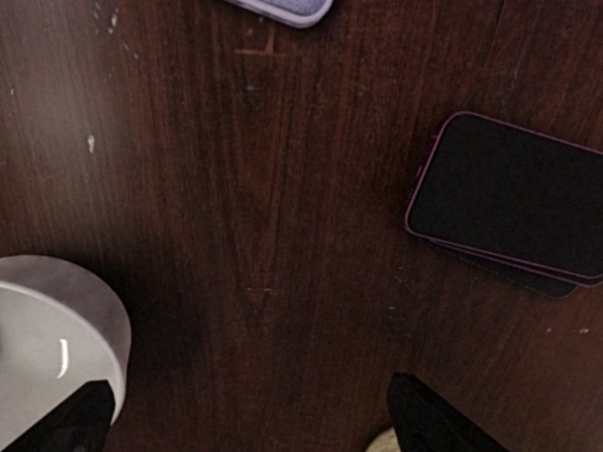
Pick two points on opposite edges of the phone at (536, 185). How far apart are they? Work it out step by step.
Physical size ≈ 7.2 cm
Endpoints: (514, 259), (552, 137)
Size in the image = sqrt((552 - 514)^2 + (259 - 137)^2) = 128 px
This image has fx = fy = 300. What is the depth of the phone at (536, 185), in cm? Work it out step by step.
Depth = focal length * physical size / size in the image = 300 * 7.2 / 128 = 16.9 cm
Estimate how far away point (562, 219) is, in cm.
18.1
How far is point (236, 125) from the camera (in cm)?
17.2
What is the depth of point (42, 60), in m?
0.152
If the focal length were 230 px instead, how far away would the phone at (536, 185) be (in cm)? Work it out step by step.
Depth = focal length * physical size / size in the image = 230 * 7.2 / 128 = 12.9 cm
